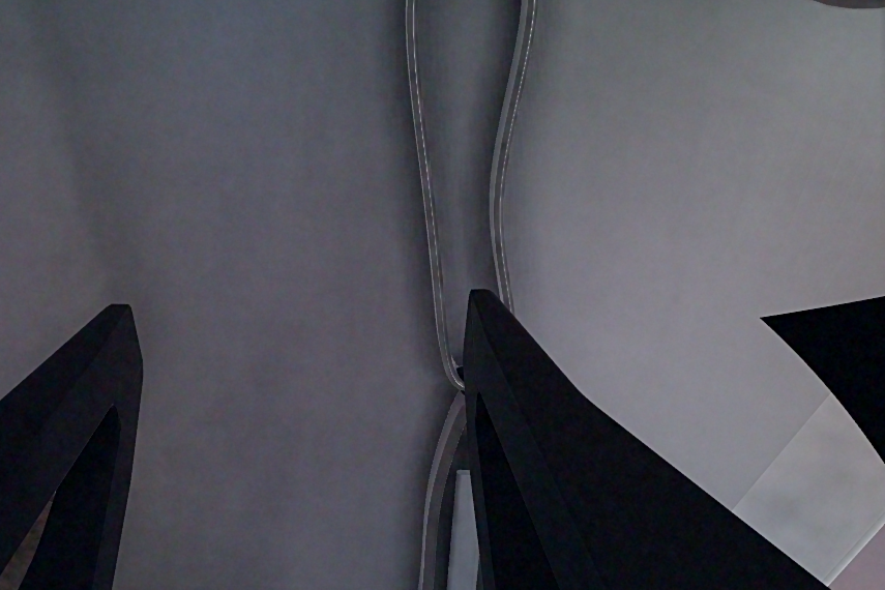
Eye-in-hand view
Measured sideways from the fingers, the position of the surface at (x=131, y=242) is four centimetres left.
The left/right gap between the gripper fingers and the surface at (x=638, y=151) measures six centimetres right.
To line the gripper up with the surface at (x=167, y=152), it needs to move three centimetres left.
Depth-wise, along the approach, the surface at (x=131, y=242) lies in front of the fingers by five centimetres.
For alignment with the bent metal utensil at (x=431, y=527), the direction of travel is right.
